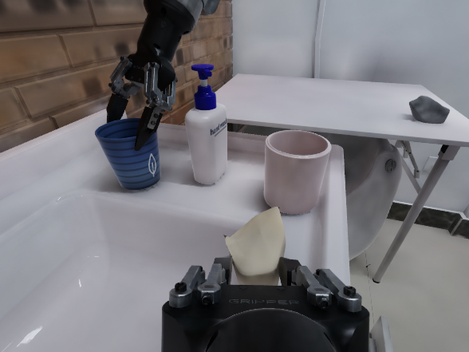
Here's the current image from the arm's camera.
Tell me the along-axis distance from the gripper's tips to the blue cup seen at (132, 169). Report lengths in millimetres.
Answer:
124 millimeters.
After a 100 millimeters push forward along its pointing axis, is the end effector still shy of the pale pink mug?
Answer:
No.
Is the closest approach of the TCP's axis to the pale pink mug within 46 millimeters?
Answer:
No.
